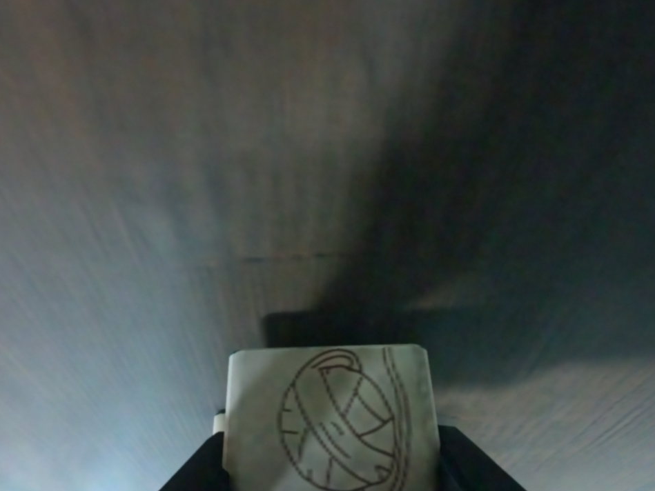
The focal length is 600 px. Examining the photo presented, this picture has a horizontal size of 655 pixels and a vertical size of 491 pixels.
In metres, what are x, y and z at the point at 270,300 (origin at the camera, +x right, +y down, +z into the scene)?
(-0.008, 0.008, 0.089)

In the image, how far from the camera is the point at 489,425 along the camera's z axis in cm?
13.8

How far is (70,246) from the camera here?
7.7 centimetres

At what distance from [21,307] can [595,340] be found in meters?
0.094

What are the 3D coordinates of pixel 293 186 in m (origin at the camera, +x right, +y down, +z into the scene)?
(-0.004, -0.007, 0.069)

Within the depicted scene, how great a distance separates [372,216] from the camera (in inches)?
2.90

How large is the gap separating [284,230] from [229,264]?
1.1cm

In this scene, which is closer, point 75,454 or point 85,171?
point 85,171

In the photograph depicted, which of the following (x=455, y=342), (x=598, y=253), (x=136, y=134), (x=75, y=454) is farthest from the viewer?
(x=75, y=454)

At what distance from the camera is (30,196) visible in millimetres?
69

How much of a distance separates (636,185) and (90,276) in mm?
71

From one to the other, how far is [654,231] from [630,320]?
0.026 metres

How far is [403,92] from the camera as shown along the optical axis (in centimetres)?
5.8

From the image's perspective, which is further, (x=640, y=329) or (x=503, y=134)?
(x=640, y=329)

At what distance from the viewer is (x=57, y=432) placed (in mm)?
133

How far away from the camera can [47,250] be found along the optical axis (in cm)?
7.7

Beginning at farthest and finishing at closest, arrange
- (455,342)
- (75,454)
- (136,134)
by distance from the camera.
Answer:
1. (75,454)
2. (455,342)
3. (136,134)

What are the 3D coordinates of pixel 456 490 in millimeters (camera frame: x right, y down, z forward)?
(16, 30, 72)

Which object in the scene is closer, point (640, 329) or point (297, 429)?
point (297, 429)

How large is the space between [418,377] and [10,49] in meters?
0.064

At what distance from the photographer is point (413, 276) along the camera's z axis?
8.5 cm

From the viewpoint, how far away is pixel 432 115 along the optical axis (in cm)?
6.0

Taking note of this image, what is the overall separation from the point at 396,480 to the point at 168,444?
3.24 inches
